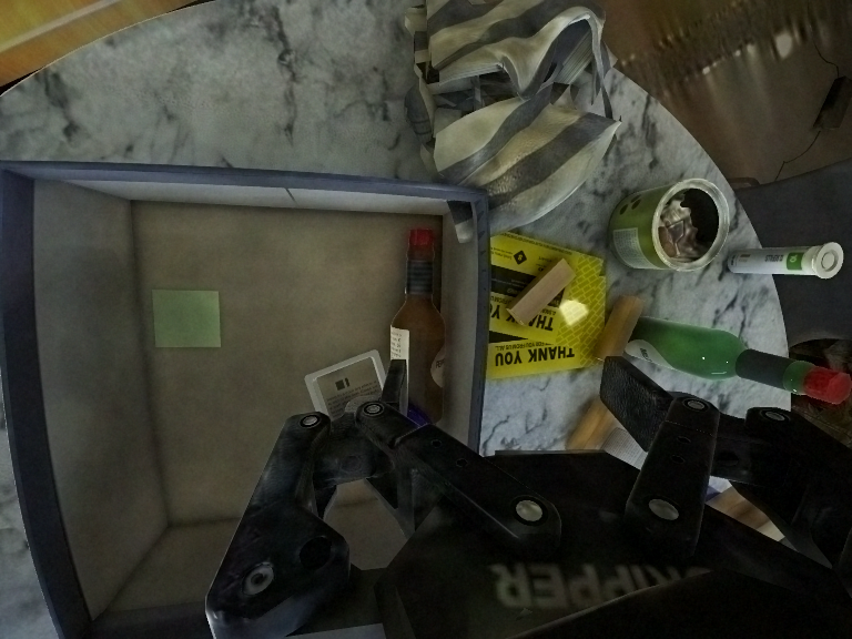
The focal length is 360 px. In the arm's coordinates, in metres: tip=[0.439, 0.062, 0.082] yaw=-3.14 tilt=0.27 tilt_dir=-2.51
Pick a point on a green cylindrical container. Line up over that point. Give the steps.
Green cylindrical container: pixel (675, 208)
Going straight down, the gripper lands at: (430, 316)
Error right in the picture ≈ 0.245 m
Error up in the picture ≈ 0.097 m
Picture right, in the arm's axes = (cos(yaw), sin(yaw)) = (cos(-3.14), sin(-3.14)) = (-1.000, -0.002)
Picture up, in the arm's axes = (-sin(yaw), cos(yaw)) = (0.002, -1.000)
Move = error right · picture right + error up · picture up = 0.245 · (-1.000, -0.002) + 0.097 · (0.002, -1.000) = (-0.245, -0.097) m
Goal = tip + move = (0.439, 0.062) + (-0.245, -0.097) = (0.194, -0.035) m
Distance to move = √((-0.245)² + (-0.097)²) = 0.264 m
Lined up to begin with (within 0.02 m)? 0.264 ≥ 0.02, so no
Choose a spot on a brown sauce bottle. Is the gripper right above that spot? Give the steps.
Brown sauce bottle: pixel (422, 320)
Going straight down, the gripper lands at: (430, 316)
Error right in the picture ≈ -0.009 m
Error up in the picture ≈ -0.002 m
Picture right, in the arm's axes = (cos(yaw), sin(yaw)) = (cos(-3.14), sin(-3.14)) = (-1.000, -0.002)
Picture up, in the arm's axes = (-sin(yaw), cos(yaw)) = (0.002, -1.000)
Move = error right · picture right + error up · picture up = -0.009 · (-1.000, -0.002) + (-0.002) · (0.002, -1.000) = (0.009, 0.002) m
Goal = tip + move = (0.439, 0.062) + (0.009, 0.002) = (0.448, 0.064) m
Distance to move = √(0.009² + 0.002²) = 0.009 m
Lined up (within 0.02 m)? 0.009 < 0.02, so yes
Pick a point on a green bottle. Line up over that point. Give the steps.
Green bottle: pixel (693, 348)
Going straight down, the gripper lands at: (430, 316)
Error right in the picture ≈ 0.238 m
Error up in the picture ≈ -0.034 m
Picture right, in the arm's axes = (cos(yaw), sin(yaw)) = (cos(-3.14), sin(-3.14)) = (-1.000, -0.002)
Picture up, in the arm's axes = (-sin(yaw), cos(yaw)) = (0.002, -1.000)
Move = error right · picture right + error up · picture up = 0.238 · (-1.000, -0.002) + (-0.034) · (0.002, -1.000) = (-0.238, 0.034) m
Goal = tip + move = (0.439, 0.062) + (-0.238, 0.034) = (0.201, 0.096) m
Distance to move = √((-0.238)² + 0.034²) = 0.240 m
Lined up to begin with (within 0.02 m)? 0.240 ≥ 0.02, so no
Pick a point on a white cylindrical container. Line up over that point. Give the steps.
White cylindrical container: pixel (793, 264)
Going straight down, the gripper lands at: (430, 316)
Error right in the picture ≈ 0.374 m
Error up in the picture ≈ 0.039 m
Picture right, in the arm's axes = (cos(yaw), sin(yaw)) = (cos(-3.14), sin(-3.14)) = (-1.000, -0.002)
Picture up, in the arm's axes = (-sin(yaw), cos(yaw)) = (0.002, -1.000)
Move = error right · picture right + error up · picture up = 0.374 · (-1.000, -0.002) + 0.039 · (0.002, -1.000) = (-0.374, -0.040) m
Goal = tip + move = (0.439, 0.062) + (-0.374, -0.040) = (0.065, 0.022) m
Distance to move = √((-0.374)² + (-0.040)²) = 0.376 m
Lined up to begin with (within 0.02 m)? 0.376 ≥ 0.02, so no
